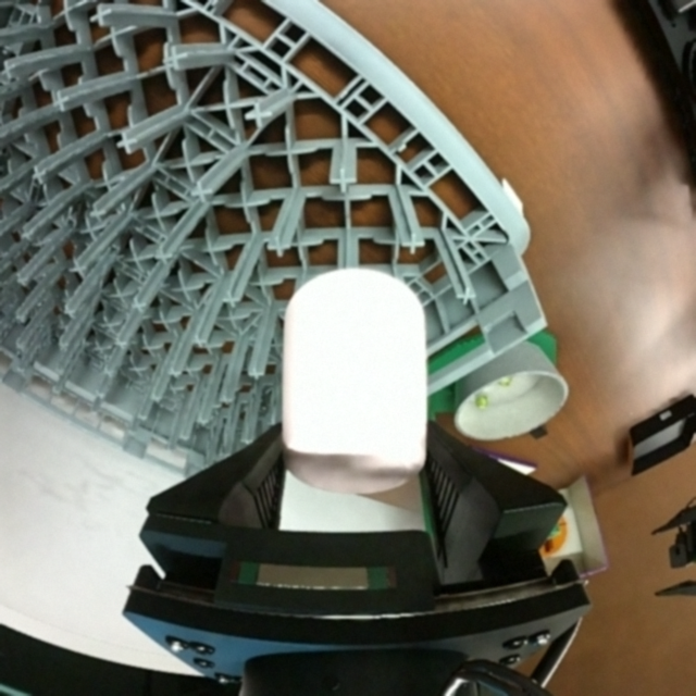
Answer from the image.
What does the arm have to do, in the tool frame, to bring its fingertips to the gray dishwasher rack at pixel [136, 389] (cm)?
The hand-frame displacement from the fingertips to the gray dishwasher rack at pixel [136, 389] is 29.7 cm left, 14.2 cm down and 24.3 cm forward.
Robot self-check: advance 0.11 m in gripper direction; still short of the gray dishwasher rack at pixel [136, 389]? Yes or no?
yes
